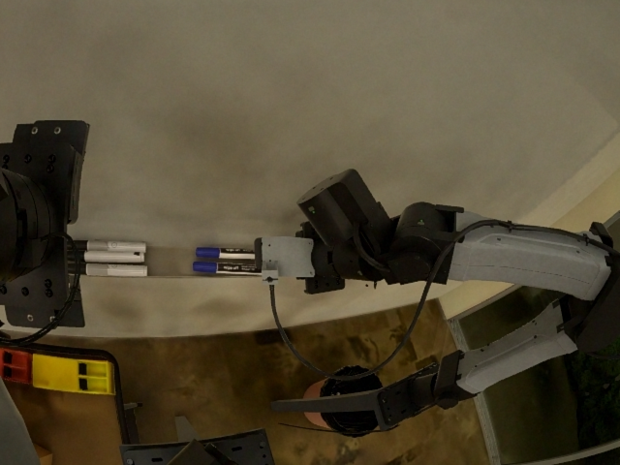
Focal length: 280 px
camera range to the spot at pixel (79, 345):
30.5 inches
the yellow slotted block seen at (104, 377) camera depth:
10.9 inches
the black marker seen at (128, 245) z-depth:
14.5 inches
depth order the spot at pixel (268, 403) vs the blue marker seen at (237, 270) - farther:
the spot at pixel (268, 403)
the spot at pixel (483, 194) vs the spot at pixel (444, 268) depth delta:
12.5 inches
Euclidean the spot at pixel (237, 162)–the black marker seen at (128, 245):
9.1 inches
